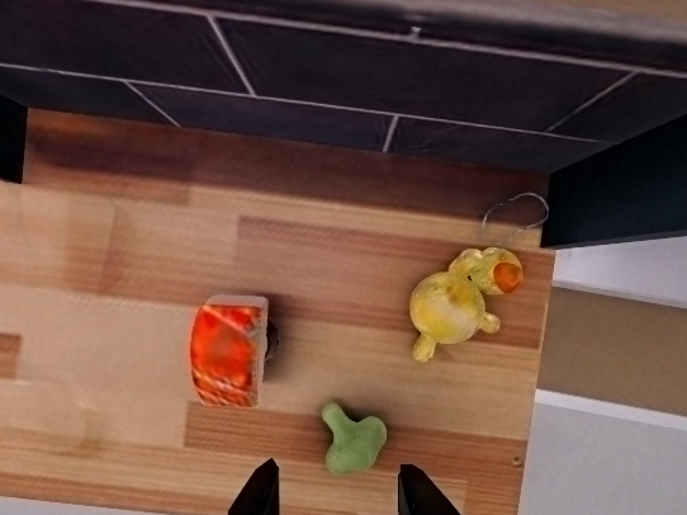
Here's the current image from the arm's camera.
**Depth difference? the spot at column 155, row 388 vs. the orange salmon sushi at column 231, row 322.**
It's 49 mm farther away.

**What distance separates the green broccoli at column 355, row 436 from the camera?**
I'd estimate 169 mm.

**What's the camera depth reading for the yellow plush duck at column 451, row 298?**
Looks like 151 mm.

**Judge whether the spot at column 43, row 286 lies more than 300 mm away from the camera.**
No.

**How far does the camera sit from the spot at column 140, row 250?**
The depth is 191 mm.

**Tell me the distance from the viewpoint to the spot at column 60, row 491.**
Its depth is about 188 mm.

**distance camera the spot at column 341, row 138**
I'd estimate 179 mm.

